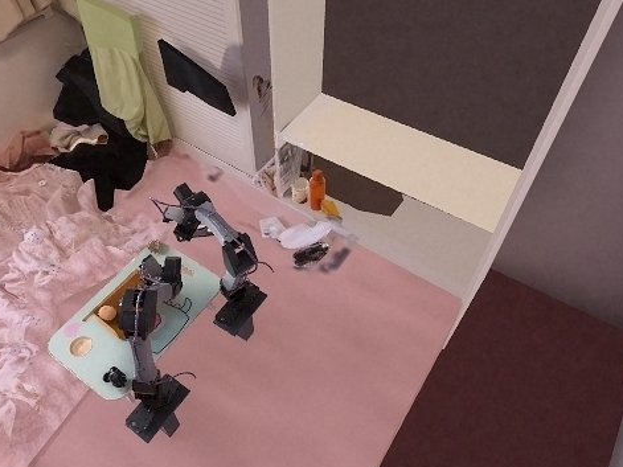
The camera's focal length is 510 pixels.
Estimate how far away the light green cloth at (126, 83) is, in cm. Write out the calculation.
Real size ≈ 73.2 cm
Edge pixels: (103, 0), (143, 141)
Apparent size = √((143 − 103)² + (141 − 0)²) = 147 px
Depth = focal length × real size ÷ apparent size = 510 × 73.2 ÷ 147 = 254.0 cm
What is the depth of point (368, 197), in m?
2.313
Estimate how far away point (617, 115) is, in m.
1.908
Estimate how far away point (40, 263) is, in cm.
222.9
